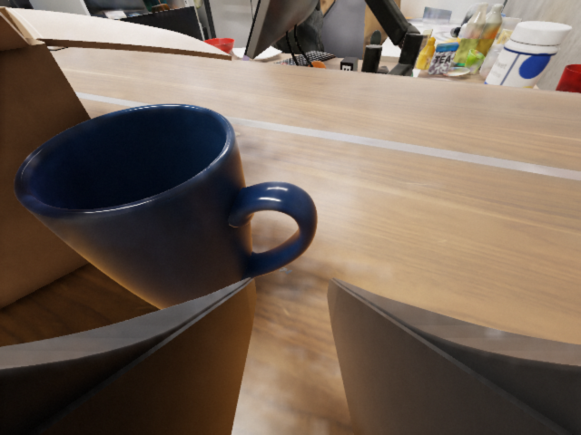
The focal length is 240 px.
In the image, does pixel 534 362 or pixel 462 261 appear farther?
pixel 462 261

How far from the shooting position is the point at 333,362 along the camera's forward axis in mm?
139

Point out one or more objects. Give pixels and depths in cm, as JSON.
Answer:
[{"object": "dark blue cup", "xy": [172, 172], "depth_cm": 15.7}, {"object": "wipes canister", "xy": [534, 58], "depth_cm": 56.7}, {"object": "yellow bottle", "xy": [426, 63], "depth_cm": 96.6}]

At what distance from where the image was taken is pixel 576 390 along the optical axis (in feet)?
0.054

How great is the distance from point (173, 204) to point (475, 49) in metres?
1.320

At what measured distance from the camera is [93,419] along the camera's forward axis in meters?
0.021

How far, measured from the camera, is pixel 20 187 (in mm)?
84

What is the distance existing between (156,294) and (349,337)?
9.4cm

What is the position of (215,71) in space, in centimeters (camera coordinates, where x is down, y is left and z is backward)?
(-30.1, 15.4, -49.8)

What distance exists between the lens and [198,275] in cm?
11.3

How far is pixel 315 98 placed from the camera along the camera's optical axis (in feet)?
1.291

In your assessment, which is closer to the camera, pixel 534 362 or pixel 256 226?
pixel 534 362

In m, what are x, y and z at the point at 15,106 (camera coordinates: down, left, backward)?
(-0.054, 0.132, -0.117)

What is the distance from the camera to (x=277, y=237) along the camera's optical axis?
0.659 ft

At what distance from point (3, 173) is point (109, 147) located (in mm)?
57

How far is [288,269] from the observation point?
0.180 metres

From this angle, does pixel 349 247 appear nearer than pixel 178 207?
No
